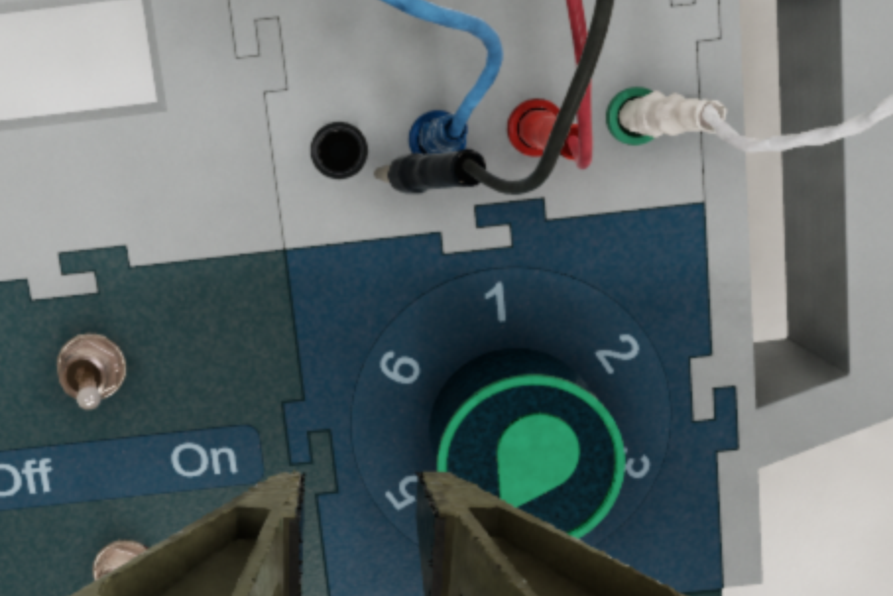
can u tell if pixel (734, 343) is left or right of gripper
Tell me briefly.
Looks like right.
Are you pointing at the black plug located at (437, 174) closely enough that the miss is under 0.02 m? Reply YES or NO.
NO.
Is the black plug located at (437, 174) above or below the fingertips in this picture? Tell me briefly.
In the picture, the black plug located at (437, 174) is above the fingertips.
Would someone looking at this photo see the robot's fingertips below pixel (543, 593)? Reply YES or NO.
NO.
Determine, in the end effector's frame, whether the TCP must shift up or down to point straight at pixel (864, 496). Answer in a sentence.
In the end effector's frame, pointing straight at pixel (864, 496) requires the gripper to move down.
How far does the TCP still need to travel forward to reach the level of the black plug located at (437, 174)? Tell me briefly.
Close to 0.045 m.
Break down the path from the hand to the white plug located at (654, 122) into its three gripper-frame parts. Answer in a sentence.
Move 0.063 m to the right, 0.049 m up and 0.071 m forward.
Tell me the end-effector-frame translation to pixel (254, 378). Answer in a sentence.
In the end effector's frame, the offset from the fingertips to pixel (254, 378) is 0.026 m to the left, 0.015 m down and 0.076 m forward.
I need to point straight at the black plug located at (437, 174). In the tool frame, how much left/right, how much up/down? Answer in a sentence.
Aligning the claw with the black plug located at (437, 174) in the gripper's frame takes 0.014 m to the right and 0.044 m up.
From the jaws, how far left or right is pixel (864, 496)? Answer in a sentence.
That's 0.176 m to the right.
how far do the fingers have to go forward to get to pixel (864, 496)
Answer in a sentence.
Pixel (864, 496) is 0.150 m ahead.
